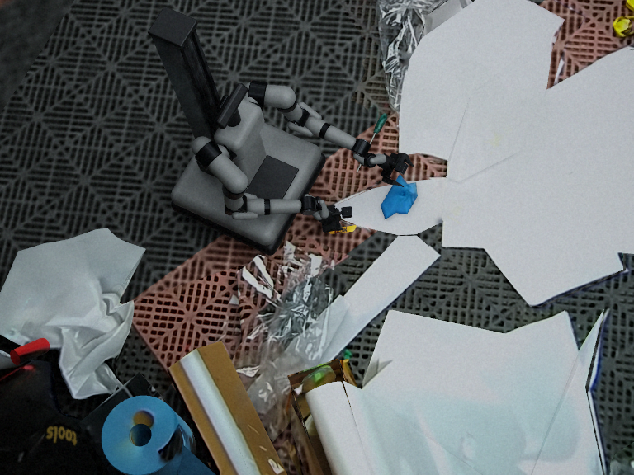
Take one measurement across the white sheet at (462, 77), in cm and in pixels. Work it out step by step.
True span ≈ 58.9 cm
Edge pixels: (412, 55), (537, 110)
Span in the image = √((537 - 412)² + (110 - 55)²) = 137 px
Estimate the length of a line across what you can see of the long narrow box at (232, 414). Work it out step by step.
True span ≈ 24.1 cm
Edge pixels: (195, 433), (253, 405)
Span in the image = √((253 - 195)² + (433 - 405)²) = 64 px
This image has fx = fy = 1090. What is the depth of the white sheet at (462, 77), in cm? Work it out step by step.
Depth = focal length · true span / span in the image = 1090 · 58.9 / 137 = 468.6 cm
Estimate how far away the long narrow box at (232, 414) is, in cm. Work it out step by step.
Depth = focal length · true span / span in the image = 1090 · 24.1 / 64 = 410.5 cm
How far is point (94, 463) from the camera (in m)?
4.084
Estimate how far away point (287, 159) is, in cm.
440.6
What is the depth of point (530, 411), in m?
4.078
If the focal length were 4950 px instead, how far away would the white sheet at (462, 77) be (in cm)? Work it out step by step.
Depth = focal length · true span / span in the image = 4950 · 58.9 / 137 = 2128.1 cm
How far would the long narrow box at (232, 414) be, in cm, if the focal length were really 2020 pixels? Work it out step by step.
Depth = focal length · true span / span in the image = 2020 · 24.1 / 64 = 760.7 cm
